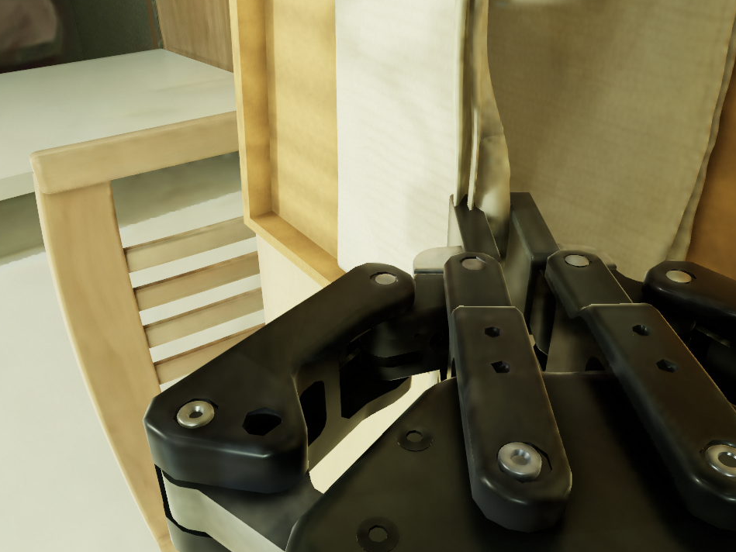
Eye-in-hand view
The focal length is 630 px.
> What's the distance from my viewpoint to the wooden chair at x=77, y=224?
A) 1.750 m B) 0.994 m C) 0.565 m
C
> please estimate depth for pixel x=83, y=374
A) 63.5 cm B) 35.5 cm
A
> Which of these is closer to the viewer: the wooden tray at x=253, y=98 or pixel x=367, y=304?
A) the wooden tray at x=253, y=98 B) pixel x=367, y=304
B
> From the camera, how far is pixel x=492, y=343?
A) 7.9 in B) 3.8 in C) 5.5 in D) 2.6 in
B
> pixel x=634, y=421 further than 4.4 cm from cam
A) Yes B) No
A
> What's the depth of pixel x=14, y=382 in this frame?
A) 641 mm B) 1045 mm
B
